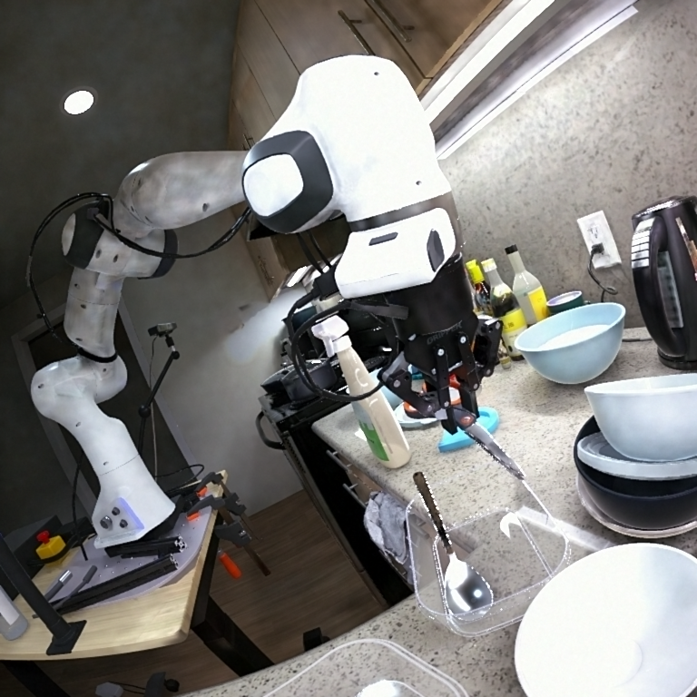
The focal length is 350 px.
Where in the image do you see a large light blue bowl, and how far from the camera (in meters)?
(559, 363), 0.479 meters

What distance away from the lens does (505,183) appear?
73.9 centimetres

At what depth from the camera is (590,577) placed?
15.9 cm

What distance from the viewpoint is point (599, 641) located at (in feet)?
0.433

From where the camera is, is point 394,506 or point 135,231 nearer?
point 135,231

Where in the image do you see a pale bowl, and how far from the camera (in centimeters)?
(669, 411), 16.1 centimeters

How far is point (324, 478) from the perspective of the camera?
3.487 feet

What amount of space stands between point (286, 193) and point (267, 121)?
1.178 metres

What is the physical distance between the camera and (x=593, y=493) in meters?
0.214

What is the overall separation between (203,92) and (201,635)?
198.1 cm

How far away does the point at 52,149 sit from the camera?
3.240 feet

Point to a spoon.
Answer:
(456, 583)

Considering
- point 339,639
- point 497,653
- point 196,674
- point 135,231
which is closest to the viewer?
point 497,653

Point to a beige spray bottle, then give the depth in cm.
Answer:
[392,441], 54.2 cm

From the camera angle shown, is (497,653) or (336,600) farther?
(336,600)

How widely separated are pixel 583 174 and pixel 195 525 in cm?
108.8

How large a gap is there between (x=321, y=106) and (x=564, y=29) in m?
0.641

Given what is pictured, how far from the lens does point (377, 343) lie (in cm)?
158.2

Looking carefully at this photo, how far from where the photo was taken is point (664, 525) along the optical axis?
0.158 meters

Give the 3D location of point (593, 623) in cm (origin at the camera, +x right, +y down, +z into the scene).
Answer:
(16.9, 18.9, 14.3)

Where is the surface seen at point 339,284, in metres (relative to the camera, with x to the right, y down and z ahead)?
(-0.006, -0.042, 0.225)
